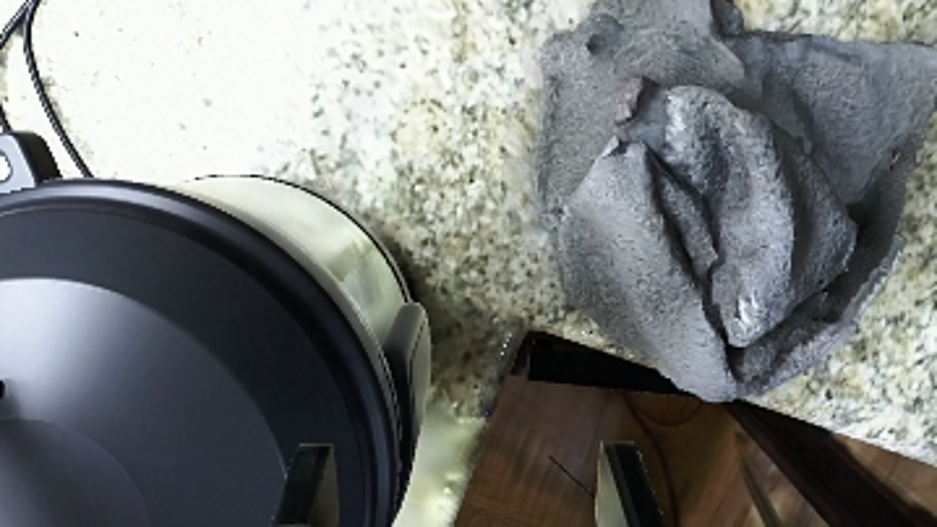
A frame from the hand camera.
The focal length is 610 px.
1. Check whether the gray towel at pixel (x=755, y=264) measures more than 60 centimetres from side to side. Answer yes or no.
No.
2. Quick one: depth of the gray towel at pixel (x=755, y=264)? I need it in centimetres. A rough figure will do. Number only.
37
